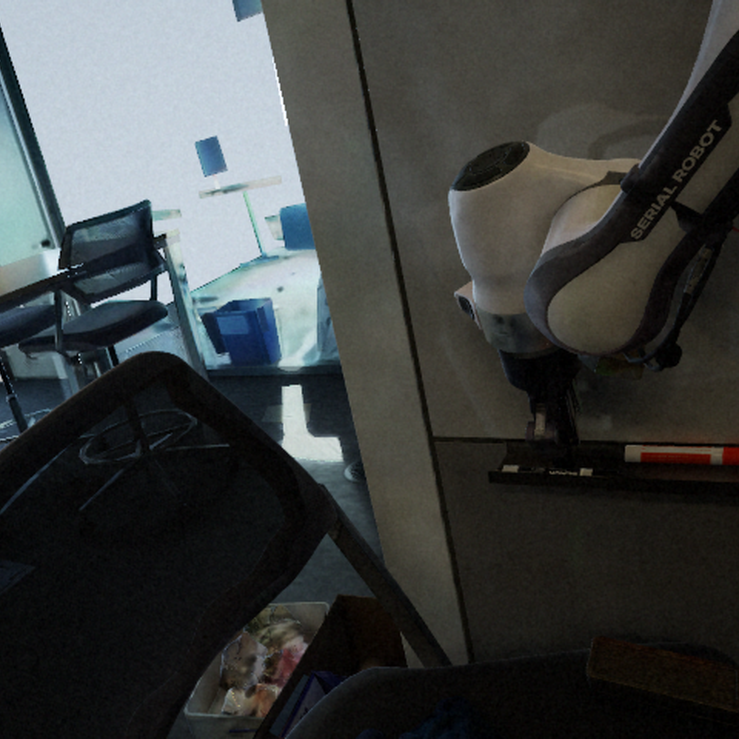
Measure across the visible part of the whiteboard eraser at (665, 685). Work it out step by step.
Real span ≈ 5.2 cm
Endpoints: (660, 708), (674, 652)
Span in pixels = √((674 − 660)² + (708 − 652)²) = 58 px
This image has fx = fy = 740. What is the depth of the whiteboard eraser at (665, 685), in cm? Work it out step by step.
Distance = focal length × real span ÷ span in pixels = 740 × 5.2 ÷ 58 = 66.3 cm
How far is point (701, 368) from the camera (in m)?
0.759
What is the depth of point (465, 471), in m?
0.947
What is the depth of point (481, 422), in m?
0.909
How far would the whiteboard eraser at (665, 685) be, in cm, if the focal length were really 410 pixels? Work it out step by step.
Distance = focal length × real span ÷ span in pixels = 410 × 5.2 ÷ 58 = 36.8 cm
